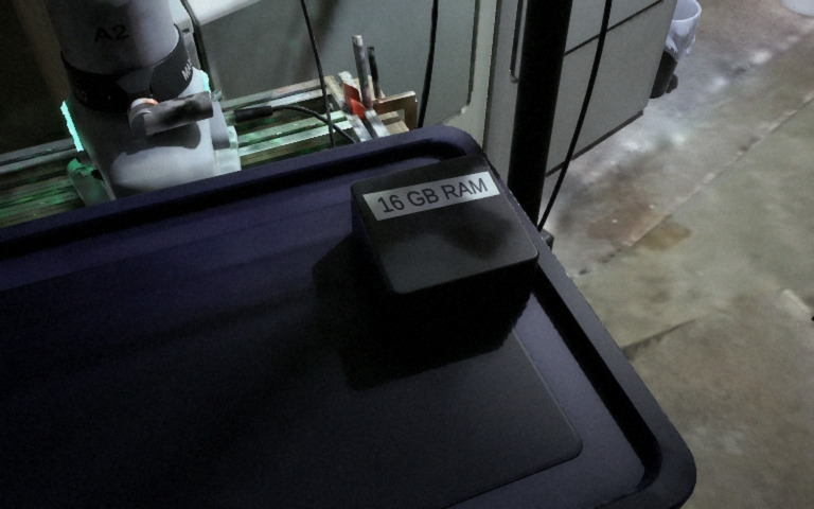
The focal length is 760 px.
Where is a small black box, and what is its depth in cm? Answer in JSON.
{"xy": [408, 245], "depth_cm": 54.1}
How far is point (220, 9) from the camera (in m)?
1.049
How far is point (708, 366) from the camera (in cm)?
164.1
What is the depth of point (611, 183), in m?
2.026
